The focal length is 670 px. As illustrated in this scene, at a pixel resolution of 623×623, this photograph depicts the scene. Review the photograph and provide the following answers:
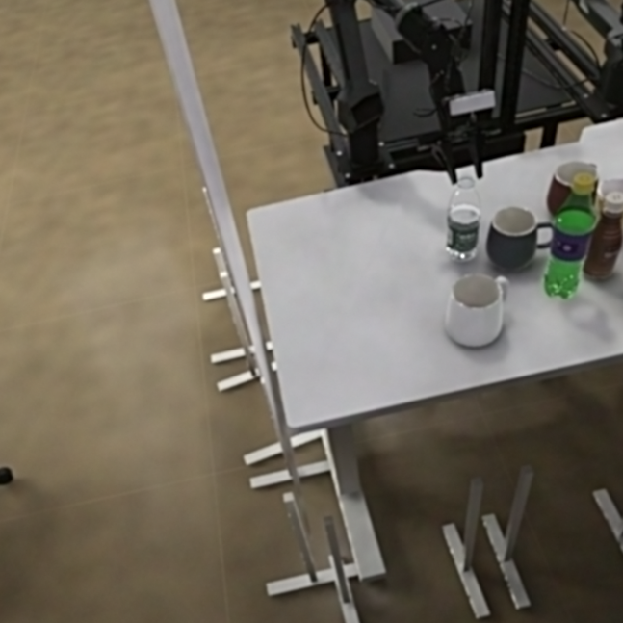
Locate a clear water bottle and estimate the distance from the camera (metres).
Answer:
[458, 249], 1.281 metres

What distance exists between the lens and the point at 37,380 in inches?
88.13

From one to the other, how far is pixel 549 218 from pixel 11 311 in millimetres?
1976

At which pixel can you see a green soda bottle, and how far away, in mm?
(573,242), 1103 mm

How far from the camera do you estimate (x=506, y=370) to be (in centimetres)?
111.7

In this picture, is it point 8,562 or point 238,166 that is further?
point 238,166

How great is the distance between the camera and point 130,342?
7.574ft

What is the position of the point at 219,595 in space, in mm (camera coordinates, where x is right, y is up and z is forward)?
(-237, -727, 1657)

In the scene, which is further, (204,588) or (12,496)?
(12,496)

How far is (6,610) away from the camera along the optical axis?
169.4 centimetres

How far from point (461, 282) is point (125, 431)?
4.243 ft

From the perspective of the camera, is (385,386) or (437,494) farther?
(437,494)

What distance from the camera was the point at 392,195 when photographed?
1470 mm

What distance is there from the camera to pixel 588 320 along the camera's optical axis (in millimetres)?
1169

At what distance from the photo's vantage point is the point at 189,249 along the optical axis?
2610 mm

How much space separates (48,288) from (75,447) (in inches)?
30.95

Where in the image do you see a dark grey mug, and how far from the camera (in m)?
[511,238], 1.214 m

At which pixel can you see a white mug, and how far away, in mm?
(465, 300), 1199 mm

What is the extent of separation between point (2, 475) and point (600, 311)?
5.513 ft

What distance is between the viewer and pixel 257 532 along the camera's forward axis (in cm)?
176.5

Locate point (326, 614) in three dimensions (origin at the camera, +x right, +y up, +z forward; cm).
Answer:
(3.8, -74.5, 159.4)
